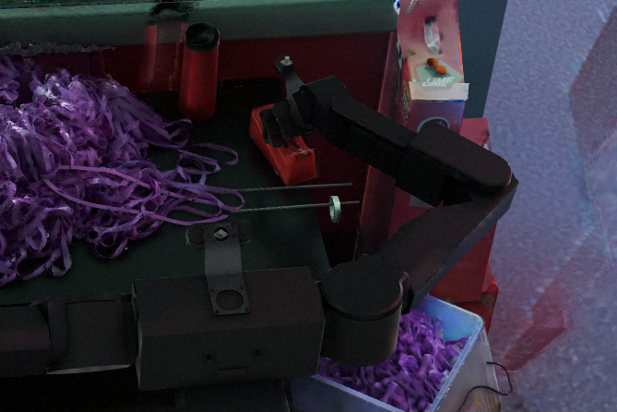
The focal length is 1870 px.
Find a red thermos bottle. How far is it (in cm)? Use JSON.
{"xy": [200, 84], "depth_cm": 328.7}
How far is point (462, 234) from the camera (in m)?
2.860
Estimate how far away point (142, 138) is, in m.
3.266
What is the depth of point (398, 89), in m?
3.411
